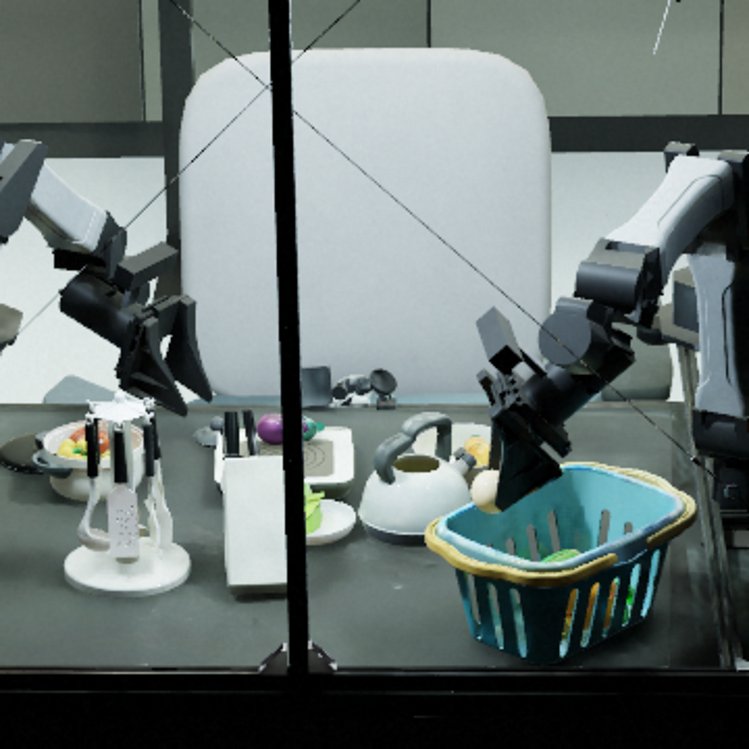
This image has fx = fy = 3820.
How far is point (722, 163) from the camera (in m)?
3.980
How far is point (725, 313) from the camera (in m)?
4.088
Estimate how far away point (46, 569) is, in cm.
418.5
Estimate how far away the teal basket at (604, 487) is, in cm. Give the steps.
Real size ≈ 26.0 cm
Edges: (464, 607), (688, 495)
Size in the image = sqrt((688 - 464)^2 + (607 - 495)^2) = 250 px
Distance = focal length * real size / size in the image = 3820 * 26.0 / 250 = 397.3 cm
